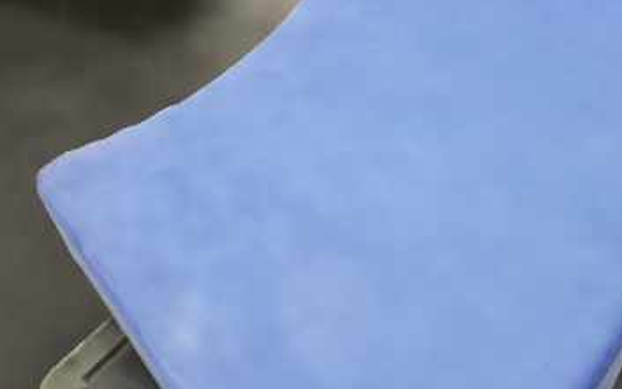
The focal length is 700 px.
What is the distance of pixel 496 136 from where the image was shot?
9.6 centimetres

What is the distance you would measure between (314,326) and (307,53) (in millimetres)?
47

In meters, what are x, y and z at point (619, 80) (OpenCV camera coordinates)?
(0.042, -0.016, 0.100)

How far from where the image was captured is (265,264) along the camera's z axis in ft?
0.287

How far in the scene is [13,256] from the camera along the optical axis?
0.146m

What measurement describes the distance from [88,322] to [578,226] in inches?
3.64

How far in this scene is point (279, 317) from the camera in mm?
83

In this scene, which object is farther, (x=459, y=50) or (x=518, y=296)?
(x=459, y=50)

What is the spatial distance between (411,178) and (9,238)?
0.321ft

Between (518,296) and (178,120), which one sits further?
(178,120)

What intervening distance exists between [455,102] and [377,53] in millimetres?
15

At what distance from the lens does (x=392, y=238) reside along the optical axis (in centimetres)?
8.8

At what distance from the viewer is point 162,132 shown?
0.337 feet

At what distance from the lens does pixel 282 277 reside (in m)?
0.086

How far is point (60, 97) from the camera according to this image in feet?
0.578

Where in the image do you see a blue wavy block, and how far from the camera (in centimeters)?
[584,80], 10.1 centimeters

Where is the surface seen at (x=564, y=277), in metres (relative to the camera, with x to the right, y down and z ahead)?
(0.028, 0.009, 0.084)
